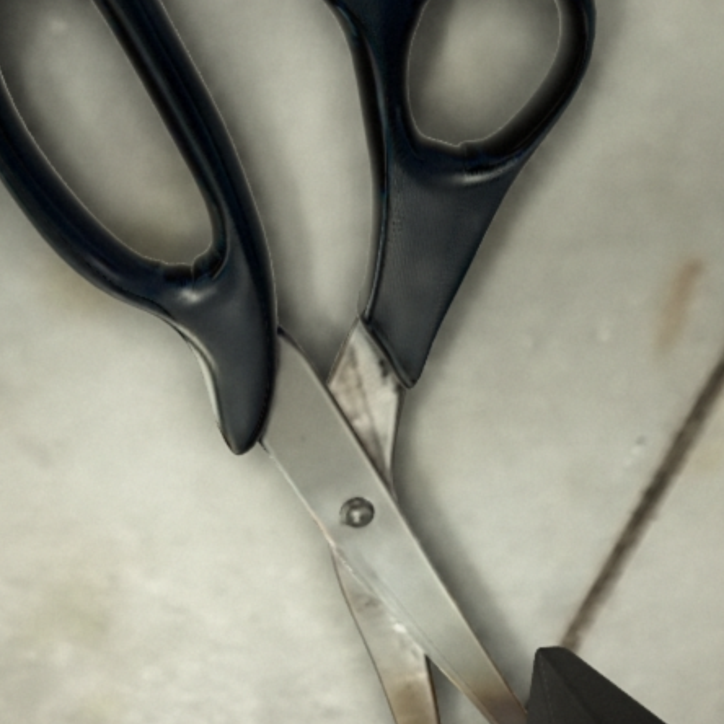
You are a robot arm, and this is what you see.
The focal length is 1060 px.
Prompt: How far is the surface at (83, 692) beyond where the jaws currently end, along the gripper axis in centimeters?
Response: 7.5

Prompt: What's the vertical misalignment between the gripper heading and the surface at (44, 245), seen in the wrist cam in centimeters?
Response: 2.5 up

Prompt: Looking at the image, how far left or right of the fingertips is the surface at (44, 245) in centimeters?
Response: 2.9 left

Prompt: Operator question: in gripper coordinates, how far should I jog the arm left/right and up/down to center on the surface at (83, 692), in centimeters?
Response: 3.0 left and 6.8 down

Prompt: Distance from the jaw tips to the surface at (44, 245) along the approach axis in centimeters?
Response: 7.4

